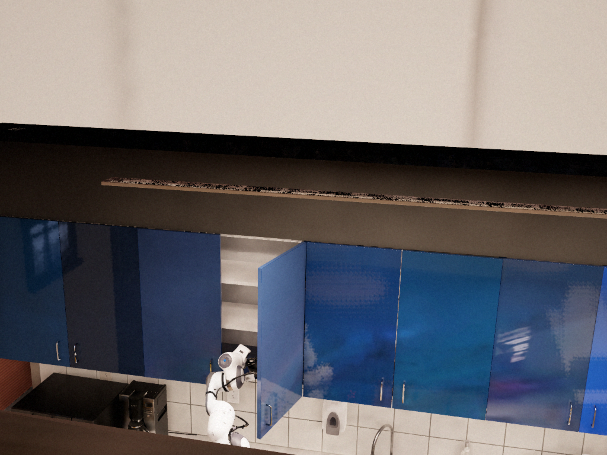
please estimate depth for the cupboard door @ (95, 327)
1. 6.68 m
2. 3.63 m
2
Looking at this photo, what's the depth of the spot at (390, 175)?
1. 3.11 m
2. 0.81 m
3. 1.26 m
4. 1.98 m
1
If I'm looking through this camera, how far away is the spot at (600, 298)?
1. 1.71 m
2. 3.04 m
3. 5.41 m
2
If I drew a straight line from the spot at (390, 175) to the cupboard door @ (95, 327), how long would it be?
1. 1.20 m
2. 1.78 m
3. 0.81 m
4. 2.63 m
2
distance from the spot at (512, 220) to the spot at (42, 157)?
1. 1.16 m
2. 2.32 m
2
Is the spot at (8, 306) more than 2 m from where the picture was taken?
1. Yes
2. No
1
Distance of the spot at (447, 217) from the lens?
1. 9.25 m
2. 1.80 m
3. 3.10 m
4. 5.36 m
3
